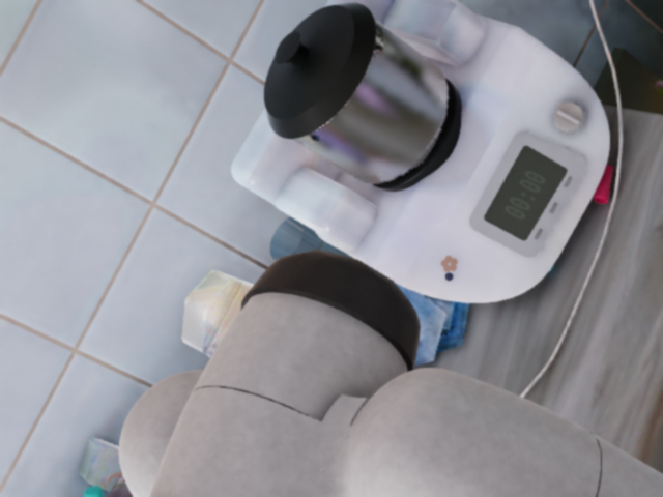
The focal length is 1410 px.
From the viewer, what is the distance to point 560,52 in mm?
2051

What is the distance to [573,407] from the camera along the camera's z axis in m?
1.45

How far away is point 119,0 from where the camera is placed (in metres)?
1.67

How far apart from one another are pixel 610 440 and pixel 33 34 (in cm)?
78.9

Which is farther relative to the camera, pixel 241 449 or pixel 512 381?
pixel 512 381

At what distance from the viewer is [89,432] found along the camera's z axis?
5.788 ft

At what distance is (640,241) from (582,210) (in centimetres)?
8.0

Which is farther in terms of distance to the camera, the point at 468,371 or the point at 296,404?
the point at 468,371

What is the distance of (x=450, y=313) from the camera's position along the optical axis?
64.72 inches

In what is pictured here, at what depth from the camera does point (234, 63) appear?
1.77m

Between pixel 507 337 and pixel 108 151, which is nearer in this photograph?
pixel 507 337

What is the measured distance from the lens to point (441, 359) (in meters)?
1.63

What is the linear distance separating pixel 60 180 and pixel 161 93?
0.538ft

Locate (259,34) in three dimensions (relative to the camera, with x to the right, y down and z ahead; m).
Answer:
(-0.091, -0.270, 1.778)

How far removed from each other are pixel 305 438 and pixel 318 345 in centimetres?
5.3

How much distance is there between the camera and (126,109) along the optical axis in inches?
66.98

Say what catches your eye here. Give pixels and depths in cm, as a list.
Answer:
- metal pot [383, 132]: 150.4 cm
- pink tube [603, 187]: 153.9 cm
- blue wrapper [461, 311]: 163.8 cm

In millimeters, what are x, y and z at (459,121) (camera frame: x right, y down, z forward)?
(142, -140, 1561)
